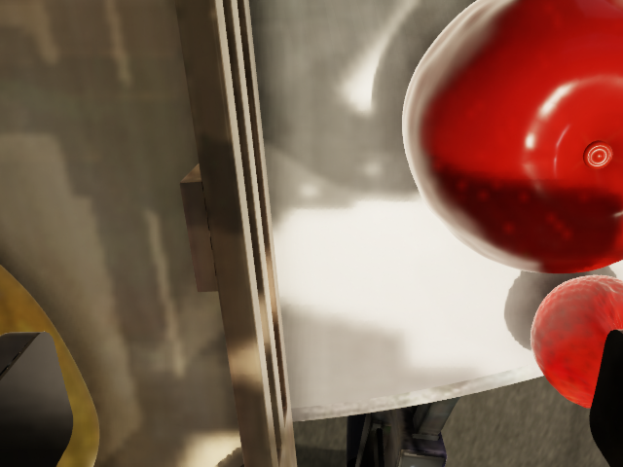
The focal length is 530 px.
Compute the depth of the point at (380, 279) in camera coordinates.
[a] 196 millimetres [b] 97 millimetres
[a] 196 millimetres
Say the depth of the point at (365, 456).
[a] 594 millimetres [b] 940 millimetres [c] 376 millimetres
[c] 376 millimetres
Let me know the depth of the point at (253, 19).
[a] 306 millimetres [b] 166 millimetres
[b] 166 millimetres
